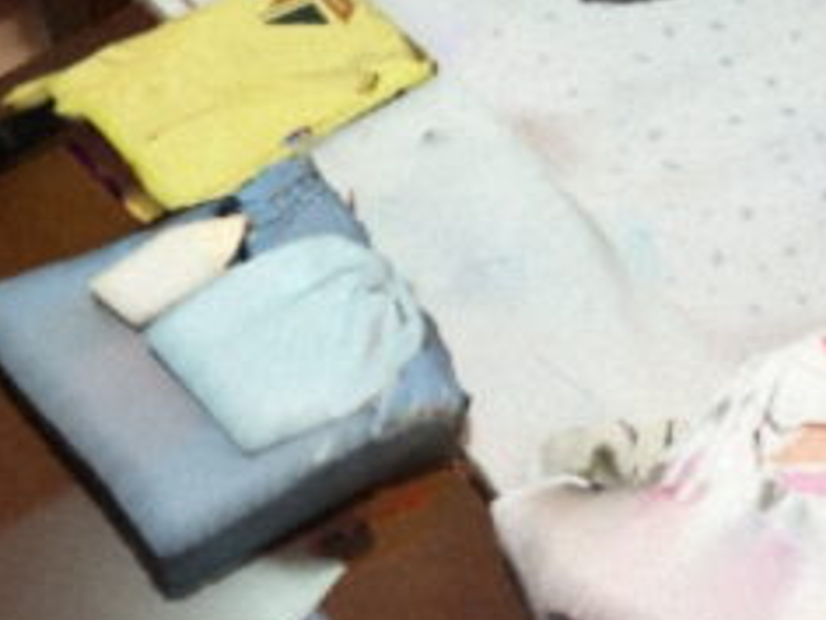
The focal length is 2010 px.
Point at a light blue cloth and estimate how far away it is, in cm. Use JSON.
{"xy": [264, 327], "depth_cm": 116.8}
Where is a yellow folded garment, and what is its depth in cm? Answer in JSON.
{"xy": [292, 54], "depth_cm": 139.6}
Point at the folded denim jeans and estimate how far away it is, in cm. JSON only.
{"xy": [194, 513], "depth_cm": 111.4}
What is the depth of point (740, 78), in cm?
140.2
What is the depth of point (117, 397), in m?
1.169
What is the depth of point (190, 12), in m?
1.417
